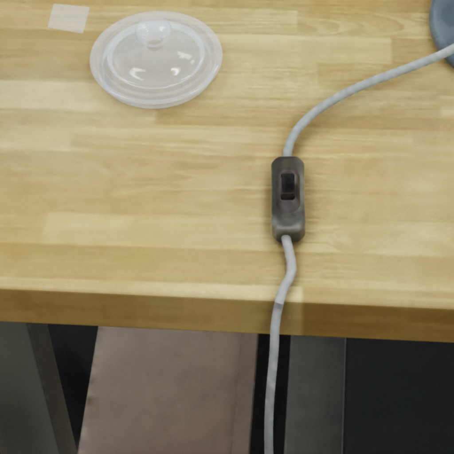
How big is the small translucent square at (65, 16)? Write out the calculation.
True size ≈ 2.7 cm
Endpoints: (51, 14), (86, 20)
Size in pixels = sqrt((86 - 51)^2 + (20 - 14)^2) = 36 px
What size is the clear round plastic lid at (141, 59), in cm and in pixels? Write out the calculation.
True size ≈ 9.3 cm
Endpoints: (89, 59), (222, 59)
Size in pixels = 222 - 89 = 133 px
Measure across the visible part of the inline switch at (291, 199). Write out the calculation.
True size ≈ 2.1 cm
Endpoints: (271, 199), (304, 199)
Size in pixels = 304 - 271 = 33 px
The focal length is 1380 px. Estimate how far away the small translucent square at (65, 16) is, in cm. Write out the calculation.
Depth = focal length * true size / size in pixels = 1380 * 2.7 / 36 = 103.5 cm
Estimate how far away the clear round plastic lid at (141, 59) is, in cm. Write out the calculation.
Depth = focal length * true size / size in pixels = 1380 * 9.3 / 133 = 96.5 cm
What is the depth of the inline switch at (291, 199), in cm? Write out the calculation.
Depth = focal length * true size / size in pixels = 1380 * 2.1 / 33 = 87.8 cm
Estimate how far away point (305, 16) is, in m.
1.010
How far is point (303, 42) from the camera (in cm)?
99.3
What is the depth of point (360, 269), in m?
0.863
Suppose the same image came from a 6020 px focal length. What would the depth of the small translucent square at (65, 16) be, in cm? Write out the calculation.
Depth = focal length * true size / size in pixels = 6020 * 2.7 / 36 = 451.5 cm
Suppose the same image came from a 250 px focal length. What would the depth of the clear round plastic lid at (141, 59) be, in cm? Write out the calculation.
Depth = focal length * true size / size in pixels = 250 * 9.3 / 133 = 17.5 cm
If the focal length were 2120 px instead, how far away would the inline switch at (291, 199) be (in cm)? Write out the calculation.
Depth = focal length * true size / size in pixels = 2120 * 2.1 / 33 = 134.9 cm
